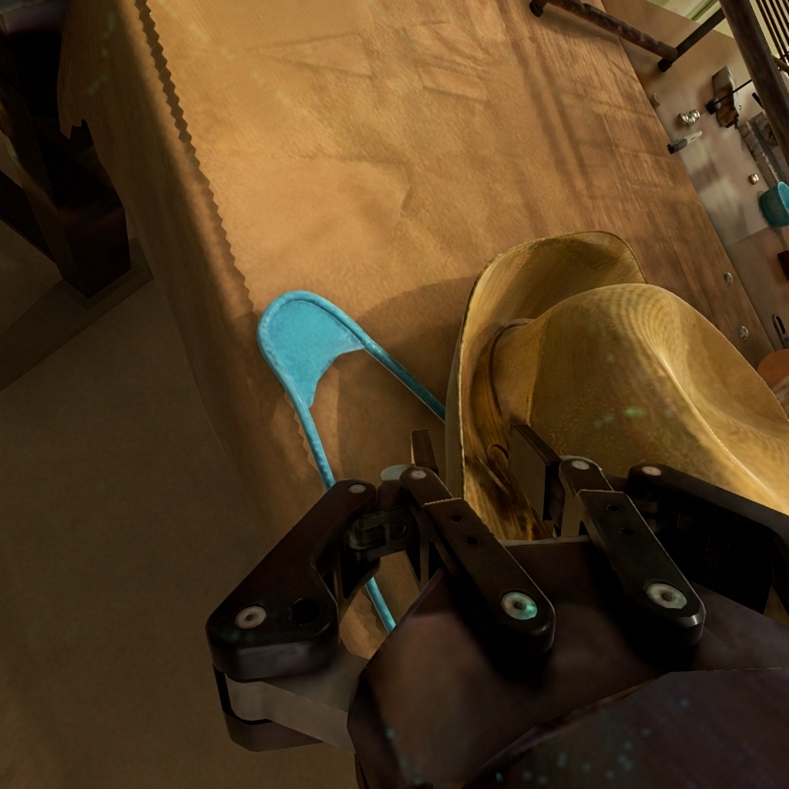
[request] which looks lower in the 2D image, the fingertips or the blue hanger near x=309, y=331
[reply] The fingertips.
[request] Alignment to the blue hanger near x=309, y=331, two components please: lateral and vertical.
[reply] Left: 72 millimeters and up: 41 millimeters.
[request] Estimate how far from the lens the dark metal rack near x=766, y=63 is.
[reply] Roughly 310 millimeters.
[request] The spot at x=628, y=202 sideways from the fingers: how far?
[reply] Right: 241 millimeters.
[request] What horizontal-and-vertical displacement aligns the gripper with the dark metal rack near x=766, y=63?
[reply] Right: 258 millimeters and up: 221 millimeters.
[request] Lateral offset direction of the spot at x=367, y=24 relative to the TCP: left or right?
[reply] Left.
